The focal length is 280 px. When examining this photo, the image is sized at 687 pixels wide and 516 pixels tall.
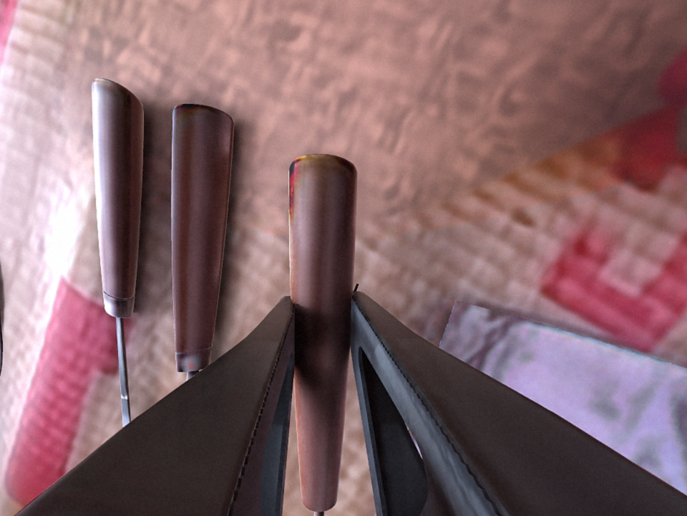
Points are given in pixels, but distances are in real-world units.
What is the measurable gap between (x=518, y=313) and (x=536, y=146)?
6.1 cm

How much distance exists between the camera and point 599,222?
0.11 metres

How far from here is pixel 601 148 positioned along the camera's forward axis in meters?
0.11

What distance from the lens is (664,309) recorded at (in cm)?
10.9

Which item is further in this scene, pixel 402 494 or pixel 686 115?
pixel 686 115

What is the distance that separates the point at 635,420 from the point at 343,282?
0.367ft

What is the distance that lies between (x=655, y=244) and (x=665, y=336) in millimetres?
32

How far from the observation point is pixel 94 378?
12.9 cm

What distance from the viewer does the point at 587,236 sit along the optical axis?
0.11 m

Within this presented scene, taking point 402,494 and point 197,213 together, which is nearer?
point 402,494

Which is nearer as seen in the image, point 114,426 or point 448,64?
point 448,64

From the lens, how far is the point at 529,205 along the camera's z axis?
11.1cm

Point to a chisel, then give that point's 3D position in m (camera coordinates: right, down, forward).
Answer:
[336,193], at (-0.003, -0.018, 0.079)

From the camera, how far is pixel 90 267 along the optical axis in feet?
0.38

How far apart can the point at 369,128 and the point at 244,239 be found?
7.1cm

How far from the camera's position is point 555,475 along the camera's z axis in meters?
0.03

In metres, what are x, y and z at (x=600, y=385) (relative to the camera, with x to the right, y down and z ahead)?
(0.087, 0.044, 0.109)

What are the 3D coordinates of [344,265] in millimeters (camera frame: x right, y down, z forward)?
(-1, 2, 83)
